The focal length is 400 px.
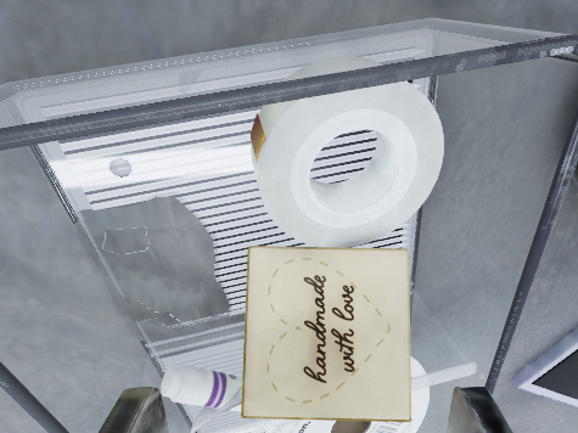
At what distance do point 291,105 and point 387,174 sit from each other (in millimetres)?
39

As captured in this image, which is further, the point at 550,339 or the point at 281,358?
the point at 550,339

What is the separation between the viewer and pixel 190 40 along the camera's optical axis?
0.107m

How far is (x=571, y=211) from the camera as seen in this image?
0.170 metres

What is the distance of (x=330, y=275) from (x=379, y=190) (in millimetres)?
30

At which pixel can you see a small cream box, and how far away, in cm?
(331, 360), 11.8 cm

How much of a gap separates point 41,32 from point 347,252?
96 mm

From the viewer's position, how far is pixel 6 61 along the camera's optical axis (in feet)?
0.341

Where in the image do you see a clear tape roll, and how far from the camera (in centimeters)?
[403, 174], 11.6 centimeters

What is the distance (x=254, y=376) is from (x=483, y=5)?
0.407 ft

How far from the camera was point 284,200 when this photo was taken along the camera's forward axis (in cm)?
11.3

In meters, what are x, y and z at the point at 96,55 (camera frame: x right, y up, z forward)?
(-0.047, 0.040, 0.106)

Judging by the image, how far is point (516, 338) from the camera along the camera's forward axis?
220mm

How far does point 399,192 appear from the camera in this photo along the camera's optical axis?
0.390 ft

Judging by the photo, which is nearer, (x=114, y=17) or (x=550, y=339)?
(x=114, y=17)

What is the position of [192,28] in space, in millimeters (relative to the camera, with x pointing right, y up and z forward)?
(-24, 47, 105)

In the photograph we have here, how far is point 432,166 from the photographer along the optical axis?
116 millimetres

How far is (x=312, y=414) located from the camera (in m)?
0.115

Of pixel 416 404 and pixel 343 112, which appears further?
pixel 416 404
